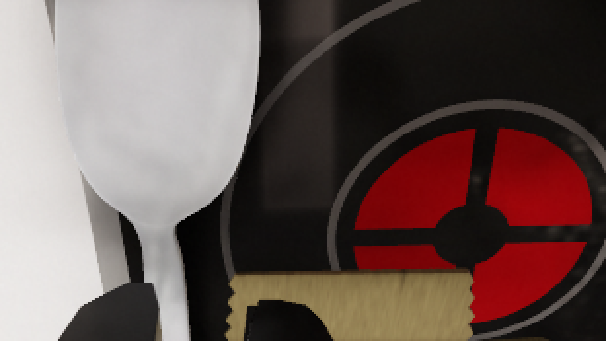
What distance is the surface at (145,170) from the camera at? 12.5 cm
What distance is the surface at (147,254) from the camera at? 12.6 cm
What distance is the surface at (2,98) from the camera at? 13.0 cm
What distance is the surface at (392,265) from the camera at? 14.5 cm
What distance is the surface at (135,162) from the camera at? 12.4 cm
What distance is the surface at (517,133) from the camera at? 13.1 cm
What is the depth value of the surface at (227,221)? 13.8 cm
